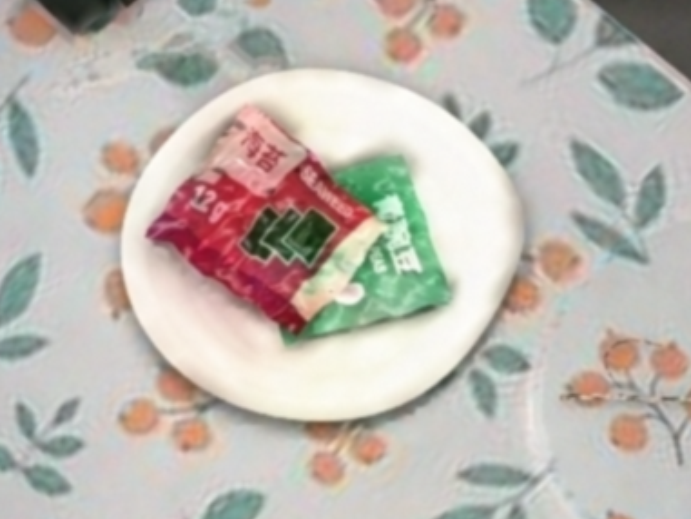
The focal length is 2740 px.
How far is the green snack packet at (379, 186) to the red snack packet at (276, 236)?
0.07 m.

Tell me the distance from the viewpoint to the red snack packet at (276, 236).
1.49 m.

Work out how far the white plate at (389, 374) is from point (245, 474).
0.09 m.

